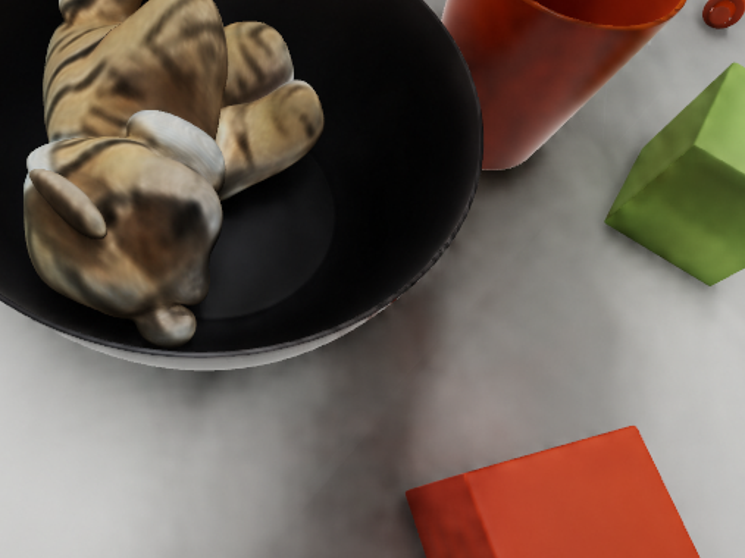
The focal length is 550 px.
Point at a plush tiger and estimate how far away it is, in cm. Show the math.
Pixel: (108, 197)
Opposite edges: (41, 278), (215, 7)
Size in the image = sqrt((215 - 41)^2 + (278 - 7)^2) = 322 px
Physical size ≈ 9.2 cm
Depth = focal length * physical size / size in the image = 550 * 9.2 / 322 = 15.7 cm
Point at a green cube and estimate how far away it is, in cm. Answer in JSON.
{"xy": [707, 190], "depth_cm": 20.7}
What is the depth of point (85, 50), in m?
0.166
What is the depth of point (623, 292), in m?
0.233
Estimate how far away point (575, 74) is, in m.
0.185
